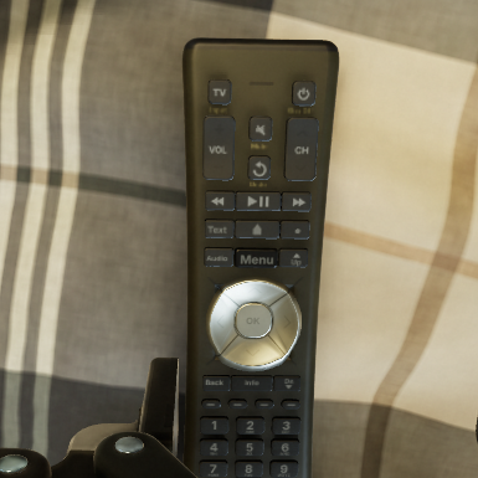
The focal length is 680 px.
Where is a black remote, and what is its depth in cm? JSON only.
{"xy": [266, 399], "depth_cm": 24.6}
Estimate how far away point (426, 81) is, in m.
0.24
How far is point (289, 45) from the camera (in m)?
0.21
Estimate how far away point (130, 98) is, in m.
0.24
